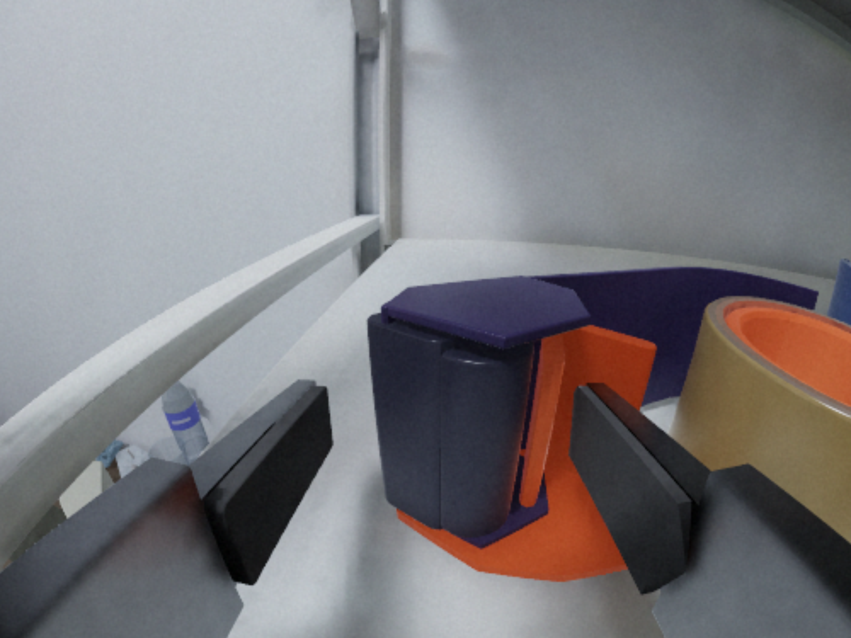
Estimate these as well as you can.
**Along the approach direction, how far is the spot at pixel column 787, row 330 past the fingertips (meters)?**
About 0.02 meters.

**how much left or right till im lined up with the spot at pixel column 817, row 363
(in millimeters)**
Right by 128 millimeters.

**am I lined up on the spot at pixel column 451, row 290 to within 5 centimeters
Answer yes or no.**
Yes.

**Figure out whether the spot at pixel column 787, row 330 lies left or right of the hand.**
Right.

